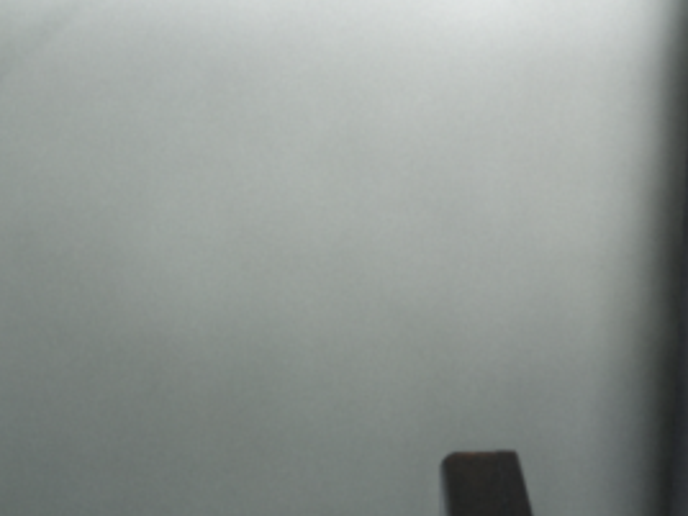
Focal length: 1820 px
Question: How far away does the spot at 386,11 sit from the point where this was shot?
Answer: Approximately 191 mm

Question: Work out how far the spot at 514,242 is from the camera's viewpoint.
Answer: Approximately 199 mm

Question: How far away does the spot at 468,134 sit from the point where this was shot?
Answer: Approximately 195 mm

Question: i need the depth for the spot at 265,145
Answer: Approximately 196 mm

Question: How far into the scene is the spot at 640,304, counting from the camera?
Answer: Approximately 200 mm

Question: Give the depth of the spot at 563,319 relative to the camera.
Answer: Approximately 201 mm

